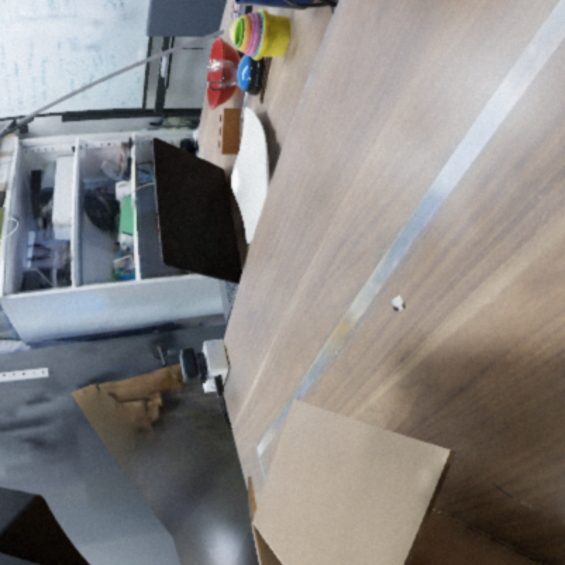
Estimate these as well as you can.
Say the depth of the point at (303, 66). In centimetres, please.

about 67.6 centimetres

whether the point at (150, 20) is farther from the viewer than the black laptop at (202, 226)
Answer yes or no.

yes

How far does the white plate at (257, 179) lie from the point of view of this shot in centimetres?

about 90.6 centimetres

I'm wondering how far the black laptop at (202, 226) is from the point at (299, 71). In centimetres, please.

about 43.6 centimetres

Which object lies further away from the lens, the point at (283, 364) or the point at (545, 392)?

the point at (283, 364)

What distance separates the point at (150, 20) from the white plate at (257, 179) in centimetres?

about 116.7 centimetres

